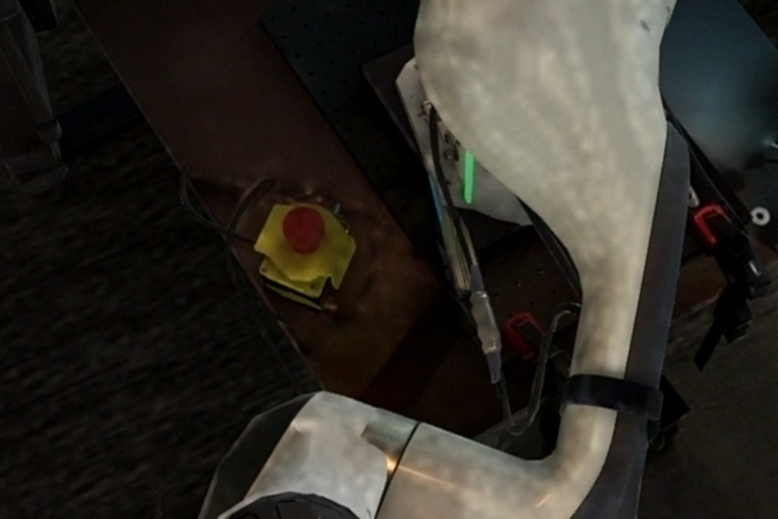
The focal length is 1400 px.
Q1. To pick up the stop button at (311,239), how wide is it across?
A1. 0.09 meters

Q2. Camera-to-stop button at (311,239) range?
A2. 1.28 meters

